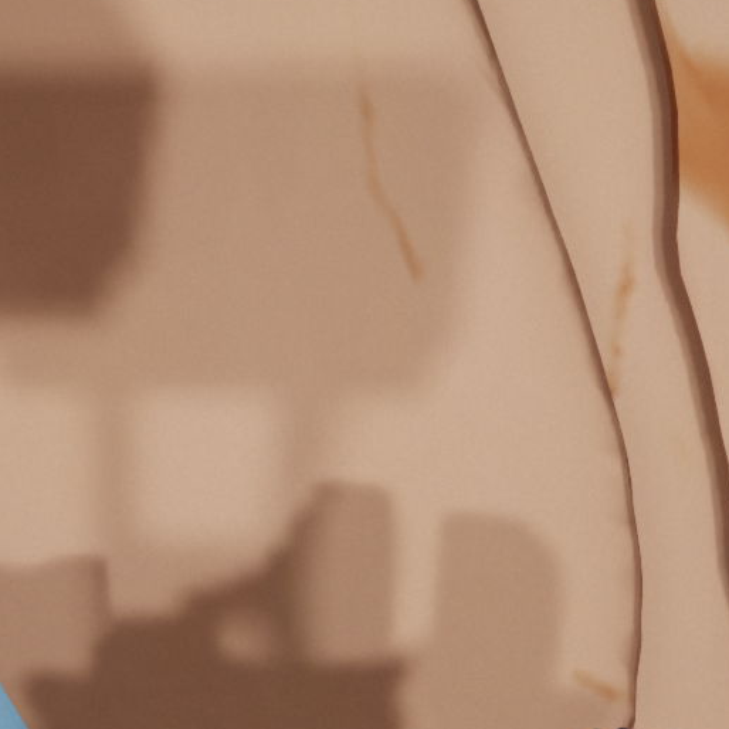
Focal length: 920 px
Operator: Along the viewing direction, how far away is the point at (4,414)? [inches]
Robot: 5.9 inches.
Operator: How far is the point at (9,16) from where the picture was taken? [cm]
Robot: 12.6 centimeters.
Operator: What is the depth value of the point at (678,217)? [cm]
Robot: 13.8 centimeters.
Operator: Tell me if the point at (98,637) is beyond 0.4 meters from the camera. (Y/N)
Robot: N.
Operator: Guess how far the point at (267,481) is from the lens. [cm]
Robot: 15.8 centimeters.
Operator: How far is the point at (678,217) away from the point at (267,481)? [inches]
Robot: 3.0 inches.
